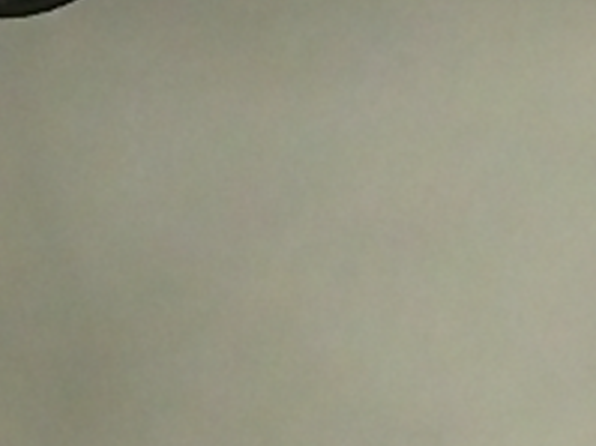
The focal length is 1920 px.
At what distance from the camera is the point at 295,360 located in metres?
0.369

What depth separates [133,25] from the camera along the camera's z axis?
1.091 ft

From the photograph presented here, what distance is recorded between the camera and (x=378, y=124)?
0.340m

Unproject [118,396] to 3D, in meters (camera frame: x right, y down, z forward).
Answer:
(-0.034, 0.034, 0.376)

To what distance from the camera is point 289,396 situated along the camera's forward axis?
373 mm

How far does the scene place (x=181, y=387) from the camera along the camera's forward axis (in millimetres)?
374

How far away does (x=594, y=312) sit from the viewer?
1.176ft

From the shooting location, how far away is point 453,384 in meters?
0.370

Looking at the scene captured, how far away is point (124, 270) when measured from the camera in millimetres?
360

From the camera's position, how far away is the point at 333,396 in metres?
0.373
